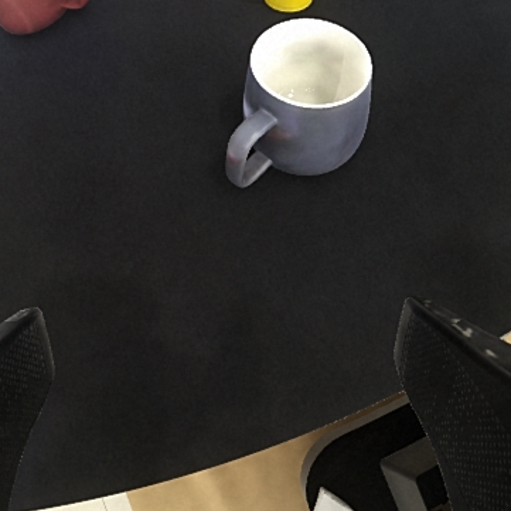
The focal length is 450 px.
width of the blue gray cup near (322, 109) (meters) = 0.087
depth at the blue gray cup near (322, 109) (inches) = 10.1
